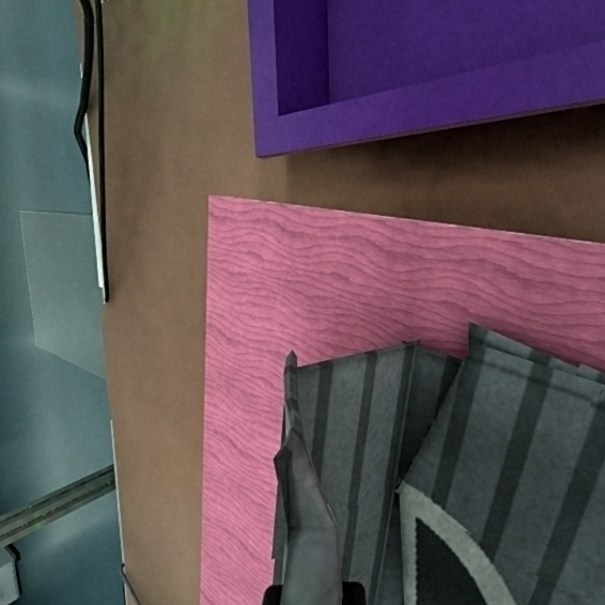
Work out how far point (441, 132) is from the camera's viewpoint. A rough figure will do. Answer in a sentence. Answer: Measured from the camera, point (441, 132) is 26 cm away.
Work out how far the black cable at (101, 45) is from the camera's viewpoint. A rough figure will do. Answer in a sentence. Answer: Measured from the camera, the black cable at (101, 45) is 40 cm away.
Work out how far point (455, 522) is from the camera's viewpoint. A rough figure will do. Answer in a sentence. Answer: Measured from the camera, point (455, 522) is 19 cm away.
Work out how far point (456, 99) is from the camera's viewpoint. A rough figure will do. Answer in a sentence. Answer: Measured from the camera, point (456, 99) is 19 cm away.
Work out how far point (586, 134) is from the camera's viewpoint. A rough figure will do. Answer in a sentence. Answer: Measured from the camera, point (586, 134) is 21 cm away.
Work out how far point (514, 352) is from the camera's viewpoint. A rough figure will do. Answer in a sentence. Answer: Measured from the camera, point (514, 352) is 16 cm away.
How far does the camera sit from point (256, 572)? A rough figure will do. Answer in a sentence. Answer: The range from the camera to point (256, 572) is 31 cm.
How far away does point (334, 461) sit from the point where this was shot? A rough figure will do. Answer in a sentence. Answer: The distance from the camera to point (334, 461) is 18 cm.
